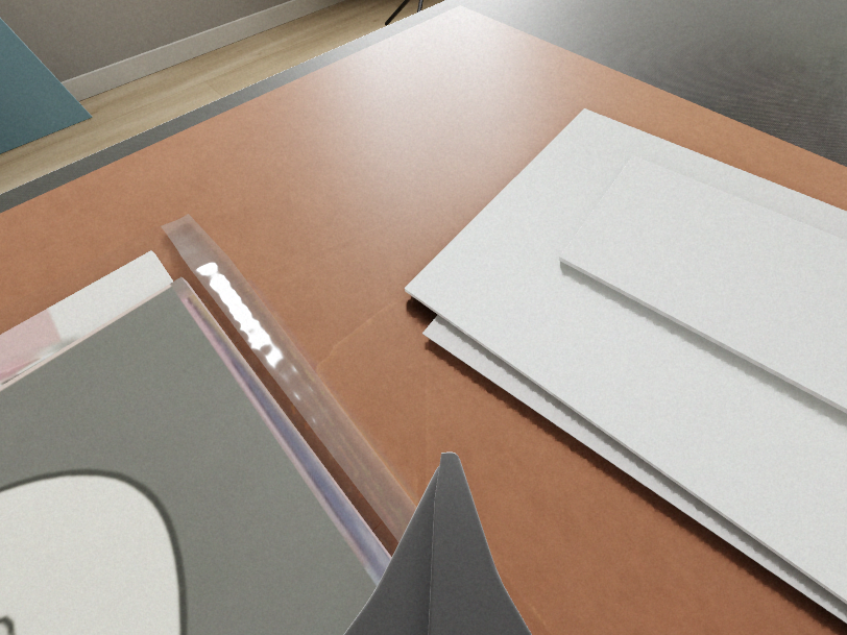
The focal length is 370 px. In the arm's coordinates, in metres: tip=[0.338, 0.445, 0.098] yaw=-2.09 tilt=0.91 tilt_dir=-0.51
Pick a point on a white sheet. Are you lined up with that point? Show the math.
White sheet: at (567, 418)
Going straight down, the gripper lands at: (458, 498)
Error right in the picture ≈ 0.048 m
Error up in the picture ≈ 0.030 m
Picture right, in the arm's axes = (cos(yaw), sin(yaw)) = (cos(-2.09), sin(-2.09)) = (-0.496, -0.868)
Picture up, in the arm's axes = (-sin(yaw), cos(yaw)) = (0.868, -0.496)
Move = error right × picture right + error up × picture up = 0.048 × (-0.496, -0.868) + 0.030 × (0.868, -0.496) = (0.002, -0.057) m
Target = tip + move = (0.338, 0.445) + (0.002, -0.057) = (0.340, 0.388) m
Distance to move = √(0.002² + (-0.057)²) = 0.057 m
Lined up (within 0.02 m)? 0.057 ≥ 0.02, so no
